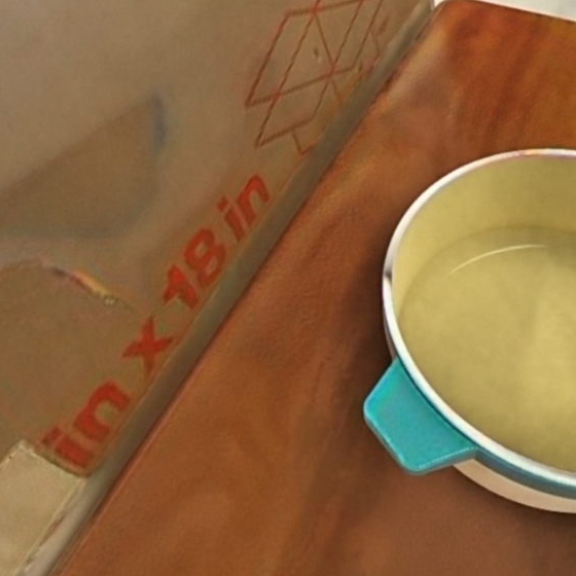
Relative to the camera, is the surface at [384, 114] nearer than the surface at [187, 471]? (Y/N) N
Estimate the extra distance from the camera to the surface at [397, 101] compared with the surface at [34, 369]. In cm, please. approx. 10 centimeters
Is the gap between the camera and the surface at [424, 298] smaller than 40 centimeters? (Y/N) Y
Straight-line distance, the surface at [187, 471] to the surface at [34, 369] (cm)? approx. 7 centimeters
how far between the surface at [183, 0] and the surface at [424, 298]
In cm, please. approx. 16 centimeters
